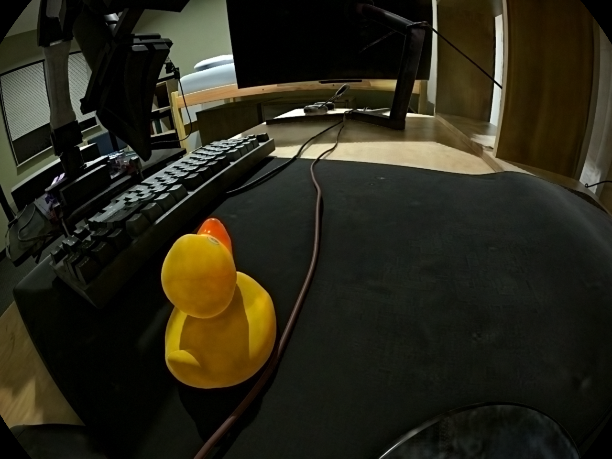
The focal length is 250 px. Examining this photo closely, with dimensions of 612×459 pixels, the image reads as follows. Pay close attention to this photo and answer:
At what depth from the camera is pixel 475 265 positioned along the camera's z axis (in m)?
0.160

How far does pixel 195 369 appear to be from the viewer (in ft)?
0.268

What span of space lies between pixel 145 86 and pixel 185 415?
0.268 meters

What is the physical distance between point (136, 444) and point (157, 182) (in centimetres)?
27.7

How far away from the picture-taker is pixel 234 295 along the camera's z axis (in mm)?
118

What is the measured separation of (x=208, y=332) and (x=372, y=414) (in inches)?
3.42

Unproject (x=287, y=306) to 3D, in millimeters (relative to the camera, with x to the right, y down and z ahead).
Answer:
(-12, 47, 147)

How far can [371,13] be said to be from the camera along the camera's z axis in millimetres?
445

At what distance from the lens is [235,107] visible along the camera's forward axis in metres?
1.857

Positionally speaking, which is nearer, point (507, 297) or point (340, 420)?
point (340, 420)

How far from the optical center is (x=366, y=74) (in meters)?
0.649

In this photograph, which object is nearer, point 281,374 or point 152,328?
point 281,374

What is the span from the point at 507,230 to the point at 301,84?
1.695m

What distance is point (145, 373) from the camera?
104 mm

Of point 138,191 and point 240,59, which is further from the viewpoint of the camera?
point 240,59

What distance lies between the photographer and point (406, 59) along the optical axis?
43.3 centimetres

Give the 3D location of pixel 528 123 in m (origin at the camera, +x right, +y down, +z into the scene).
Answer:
(0.390, -0.187, 0.278)
